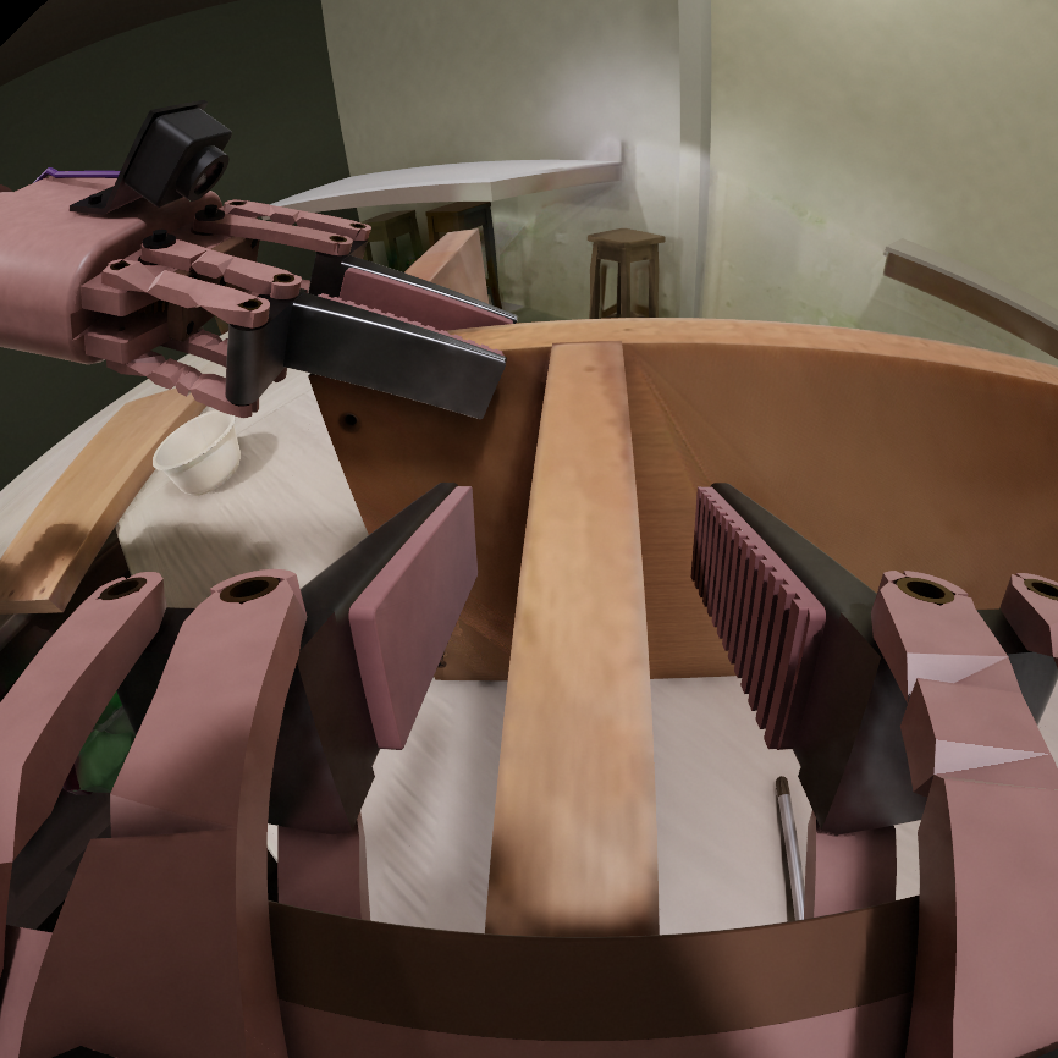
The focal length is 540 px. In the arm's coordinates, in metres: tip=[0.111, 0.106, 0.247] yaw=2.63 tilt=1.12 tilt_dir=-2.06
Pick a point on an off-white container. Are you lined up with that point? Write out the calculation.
Off-white container: pixel (210, 461)
Where the gripper would land, going straight down: (598, 795)
Offset right in the image ≈ -0.326 m
Offset up in the image ≈ 0.253 m
Image right, in the arm's axes = (cos(yaw), sin(yaw)) = (cos(2.63), sin(2.63)) = (-0.872, 0.490)
Image up, in the arm's axes = (-sin(yaw), cos(yaw)) = (-0.490, -0.872)
Move = offset right × image right + offset up × image up = -0.326 × (-0.872, 0.490) + 0.253 × (-0.490, -0.872) = (0.160, -0.380) m
Target = tip + move = (0.111, 0.106) + (0.160, -0.380) = (0.271, -0.274) m
Distance to move = √(0.160² + (-0.380)²) = 0.412 m
Lined up (within 0.02 m)? 0.412 ≥ 0.02, so no
